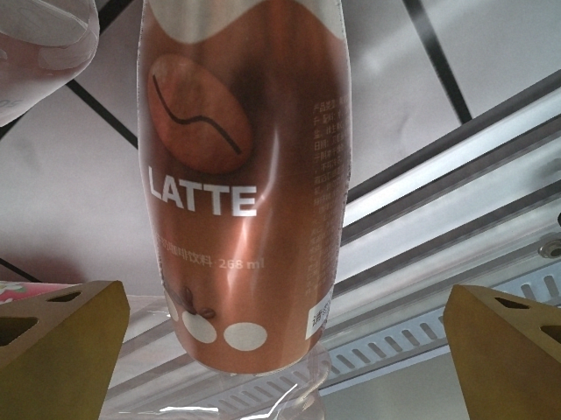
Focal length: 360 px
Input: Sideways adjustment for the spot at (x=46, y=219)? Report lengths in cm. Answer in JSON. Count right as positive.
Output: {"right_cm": -10.1}
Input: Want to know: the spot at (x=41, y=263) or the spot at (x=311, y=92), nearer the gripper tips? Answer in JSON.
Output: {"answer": "spot at (x=311, y=92)"}
